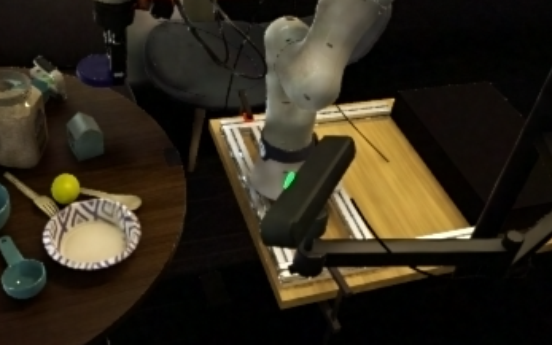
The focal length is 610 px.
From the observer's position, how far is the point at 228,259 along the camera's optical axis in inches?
93.80

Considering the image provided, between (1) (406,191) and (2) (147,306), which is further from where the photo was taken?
(2) (147,306)

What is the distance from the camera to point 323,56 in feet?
3.80

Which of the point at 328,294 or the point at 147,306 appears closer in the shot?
the point at 328,294

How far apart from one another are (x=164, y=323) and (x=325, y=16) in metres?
1.37

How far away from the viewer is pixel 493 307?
239.1 centimetres

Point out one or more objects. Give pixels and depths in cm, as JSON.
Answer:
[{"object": "patterned dish", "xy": [94, 236], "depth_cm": 102.4}, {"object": "clear container", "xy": [18, 124], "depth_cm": 104.2}, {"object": "purple lid", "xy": [93, 69], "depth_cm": 116.1}]

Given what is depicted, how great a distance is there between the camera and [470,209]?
4.894 feet

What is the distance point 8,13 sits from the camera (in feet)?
7.37

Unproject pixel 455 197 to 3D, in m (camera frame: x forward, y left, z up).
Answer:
(1.541, -0.448, -0.063)

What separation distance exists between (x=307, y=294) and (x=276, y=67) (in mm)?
478

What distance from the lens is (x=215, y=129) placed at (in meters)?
1.66

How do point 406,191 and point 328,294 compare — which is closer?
point 328,294

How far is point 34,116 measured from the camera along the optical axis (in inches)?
42.24

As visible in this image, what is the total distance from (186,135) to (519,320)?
5.310 feet

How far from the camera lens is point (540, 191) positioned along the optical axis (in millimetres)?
1491

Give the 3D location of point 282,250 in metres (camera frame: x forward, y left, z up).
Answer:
(1.343, -0.014, -0.170)

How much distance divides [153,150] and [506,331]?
169.2 centimetres
